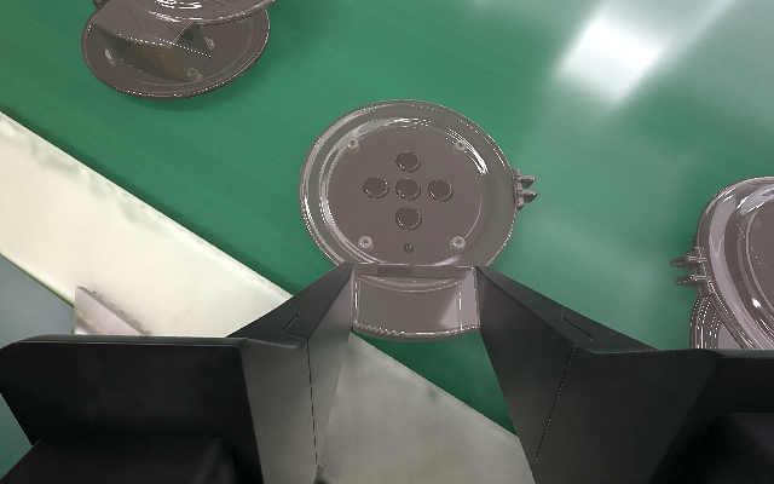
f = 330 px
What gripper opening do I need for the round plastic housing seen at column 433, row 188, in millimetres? I'd estimate 85 millimeters.
